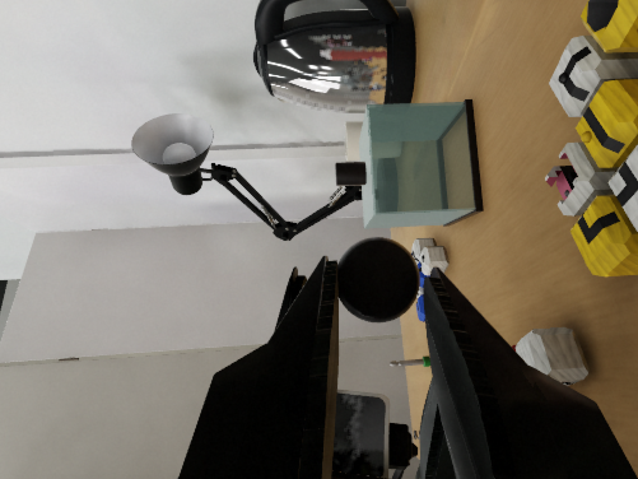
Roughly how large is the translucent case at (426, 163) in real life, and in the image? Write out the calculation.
True size: about 13.5 cm
Edges: (335, 169), (478, 161)
Size in the image = sqrt((478 - 335)^2 + (169 - 161)^2) = 143 px
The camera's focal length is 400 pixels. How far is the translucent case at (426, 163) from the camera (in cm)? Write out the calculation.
Depth = focal length * true size / size in the image = 400 * 13.5 / 143 = 37.8 cm
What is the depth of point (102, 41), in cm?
66.2
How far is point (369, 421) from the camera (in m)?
0.200
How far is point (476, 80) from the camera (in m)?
0.357
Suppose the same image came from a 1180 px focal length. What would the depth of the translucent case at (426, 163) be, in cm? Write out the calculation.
Depth = focal length * true size / size in the image = 1180 * 13.5 / 143 = 111.4 cm
